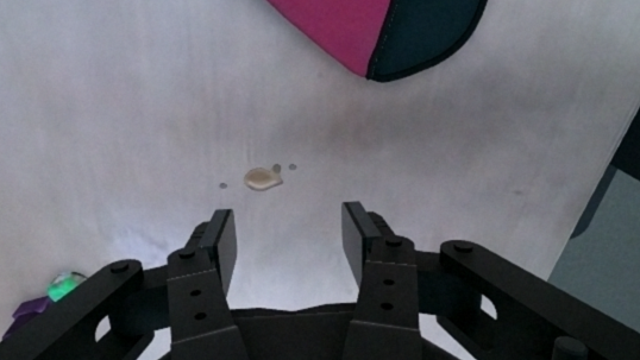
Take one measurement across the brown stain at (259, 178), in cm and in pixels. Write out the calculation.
Actual size ~ 2.8 cm
Edge pixels: (243, 182), (279, 175)
Apparent size = sqrt((279 - 243)**2 + (182 - 175)**2) = 37 px
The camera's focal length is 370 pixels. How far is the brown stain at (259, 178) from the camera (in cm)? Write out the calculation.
Distance from the camera = focal length * actual size / apparent size = 370 * 2.8 / 37 = 28.0 cm
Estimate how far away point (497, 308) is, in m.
0.088
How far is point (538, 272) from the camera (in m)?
0.335
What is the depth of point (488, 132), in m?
0.269
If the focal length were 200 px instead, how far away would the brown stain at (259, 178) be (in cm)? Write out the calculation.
Distance from the camera = focal length * actual size / apparent size = 200 * 2.8 / 37 = 15.1 cm
